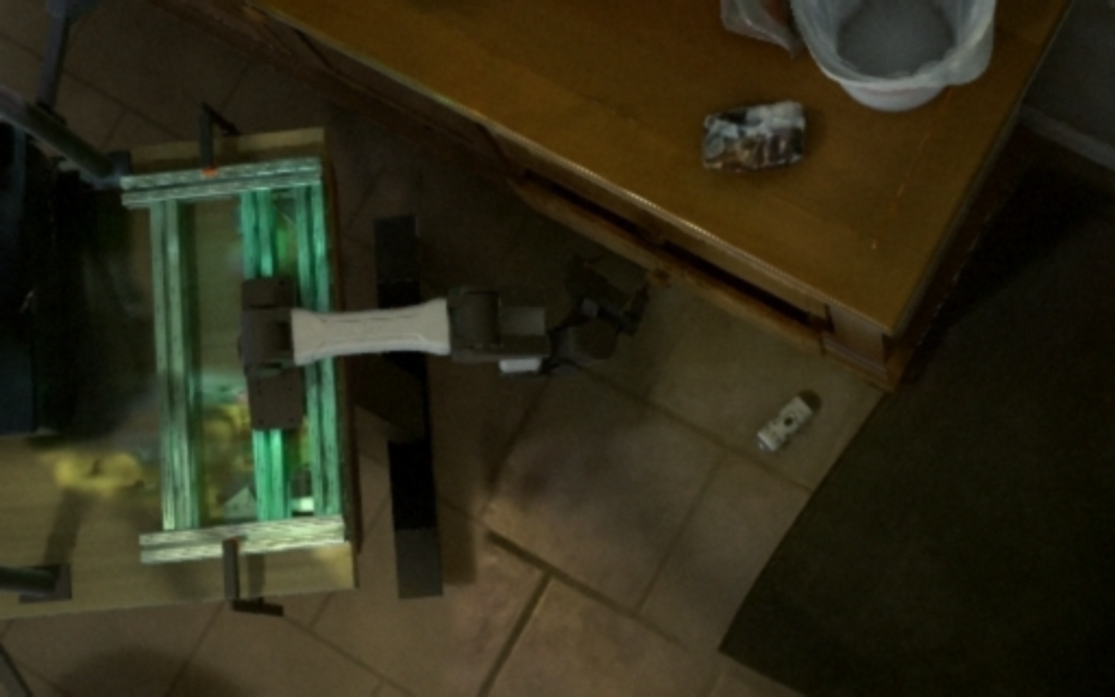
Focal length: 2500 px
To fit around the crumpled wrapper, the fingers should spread 0.13 meters.
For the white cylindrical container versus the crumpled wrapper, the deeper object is the white cylindrical container.
